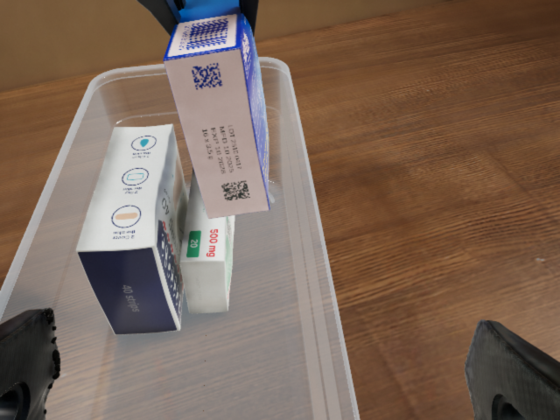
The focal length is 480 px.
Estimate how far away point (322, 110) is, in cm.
46.1
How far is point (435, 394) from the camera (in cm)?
25.6
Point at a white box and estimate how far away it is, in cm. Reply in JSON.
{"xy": [122, 232], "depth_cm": 24.2}
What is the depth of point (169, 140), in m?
0.298
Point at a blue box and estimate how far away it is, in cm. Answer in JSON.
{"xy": [206, 84], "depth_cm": 18.4}
